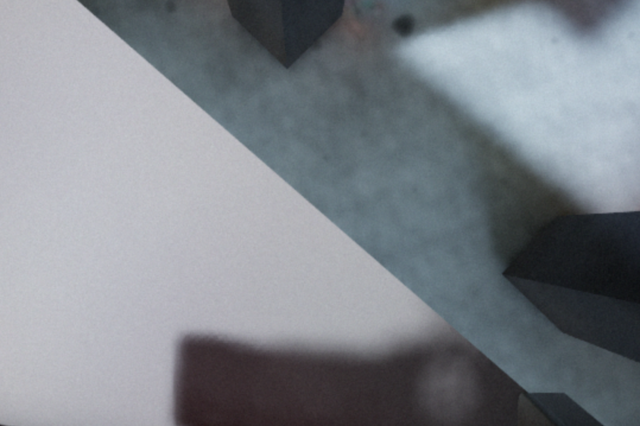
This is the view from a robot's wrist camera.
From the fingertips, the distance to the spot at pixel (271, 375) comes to 33 mm.
